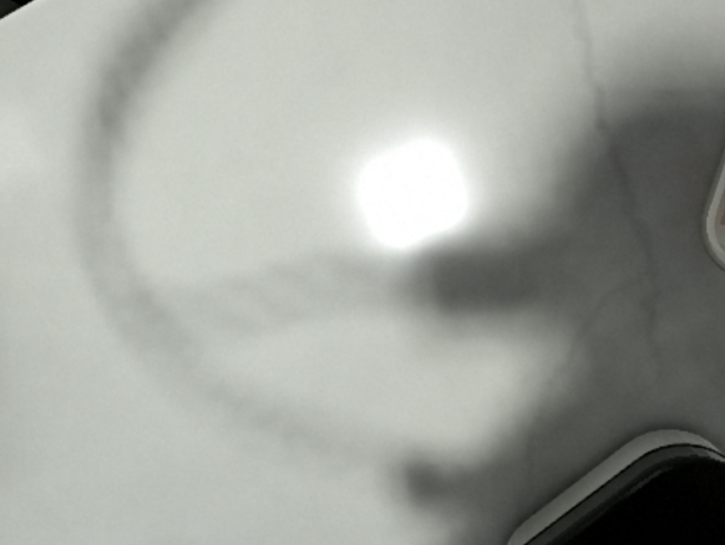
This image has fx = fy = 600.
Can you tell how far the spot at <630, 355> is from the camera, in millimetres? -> 321 millimetres
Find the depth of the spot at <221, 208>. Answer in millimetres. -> 362 millimetres
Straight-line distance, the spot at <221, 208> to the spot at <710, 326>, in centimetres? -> 28.1 centimetres
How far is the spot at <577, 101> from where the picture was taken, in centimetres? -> 32.2 centimetres
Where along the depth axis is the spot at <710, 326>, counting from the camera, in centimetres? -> 31.3 centimetres
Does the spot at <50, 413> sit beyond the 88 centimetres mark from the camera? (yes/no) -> no
